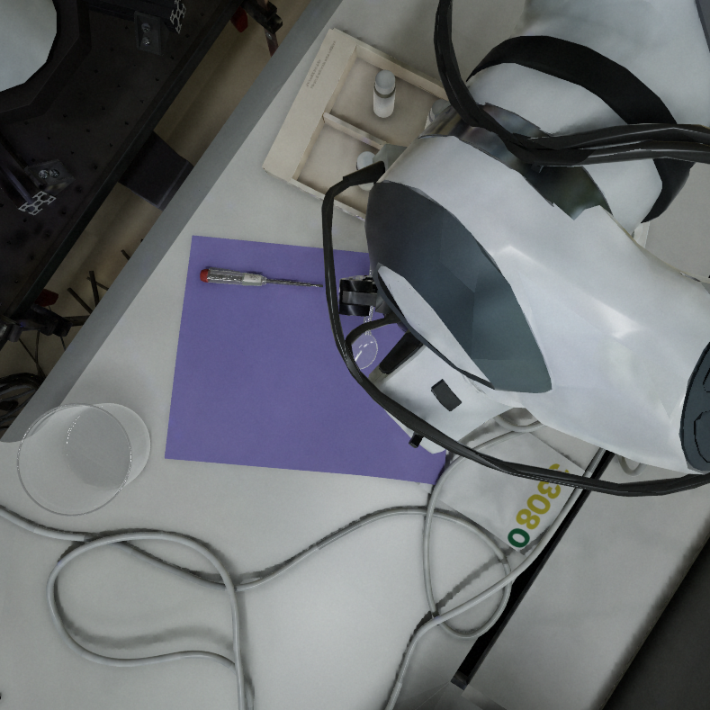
Is the camera more than 0.4 metres away from the power strip cord at (426,575)?
yes

Tell me how far into the scene the screwdriver at (238,277) sits, measured from the camera.
Estimated at 0.659 metres.

What is the direct line distance between the power strip cord at (426,575) and the screwdriver at (238,277)?
Around 0.401 metres.

How much distance separates the camera from the clear container at (110,441)?
The camera is 0.684 metres from the clear container at (110,441).

Judging from the image, how far is the small bottle at (381,99) from the clear container at (110,441)?
Straight line: 0.491 metres.

Estimate how far from the lens the small bottle at (381,99) is.
Depth: 0.606 metres.

